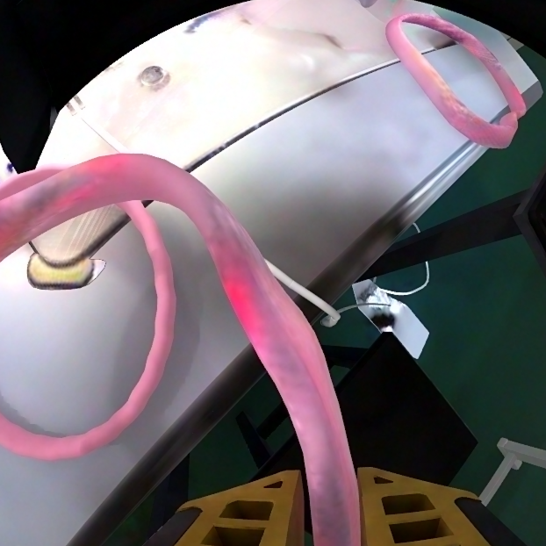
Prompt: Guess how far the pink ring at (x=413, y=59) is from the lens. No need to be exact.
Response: 24 cm

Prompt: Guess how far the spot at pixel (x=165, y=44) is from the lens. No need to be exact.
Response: 20 cm

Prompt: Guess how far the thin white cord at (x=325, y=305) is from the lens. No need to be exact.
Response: 18 cm

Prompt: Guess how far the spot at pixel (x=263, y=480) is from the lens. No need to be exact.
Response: 7 cm

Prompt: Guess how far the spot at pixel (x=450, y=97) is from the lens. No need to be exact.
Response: 23 cm

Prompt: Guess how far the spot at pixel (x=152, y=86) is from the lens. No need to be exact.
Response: 19 cm

